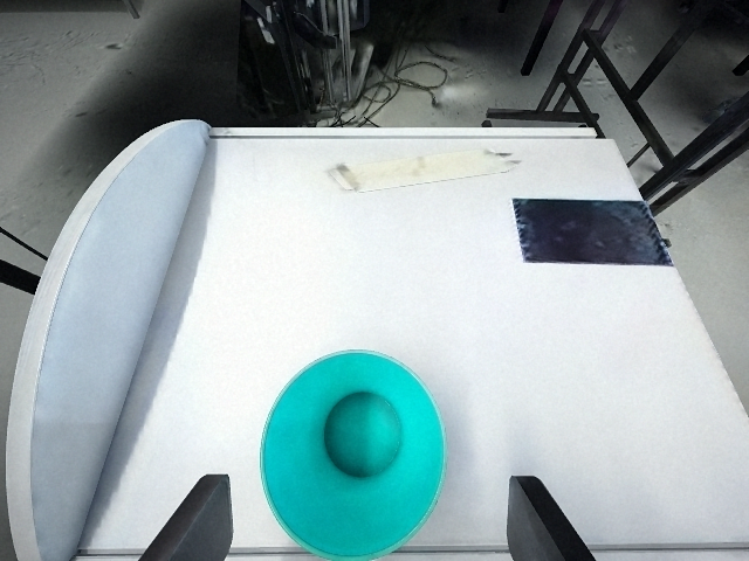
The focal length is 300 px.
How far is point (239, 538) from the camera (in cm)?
12.3
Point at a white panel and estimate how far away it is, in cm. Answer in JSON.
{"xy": [89, 254], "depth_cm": 12.7}
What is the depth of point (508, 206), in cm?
19.6
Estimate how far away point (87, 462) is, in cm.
12.6
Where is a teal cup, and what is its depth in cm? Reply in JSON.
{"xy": [362, 431], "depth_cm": 13.7}
